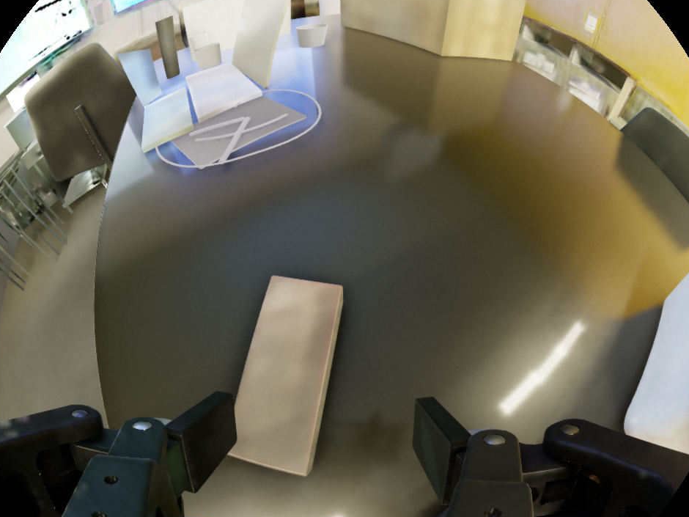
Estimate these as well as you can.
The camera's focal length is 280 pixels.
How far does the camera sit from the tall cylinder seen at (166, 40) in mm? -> 473
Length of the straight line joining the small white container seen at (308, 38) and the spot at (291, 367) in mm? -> 791
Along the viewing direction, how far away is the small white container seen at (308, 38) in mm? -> 585
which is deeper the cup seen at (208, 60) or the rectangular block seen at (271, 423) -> cup
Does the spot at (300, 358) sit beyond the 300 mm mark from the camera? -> no
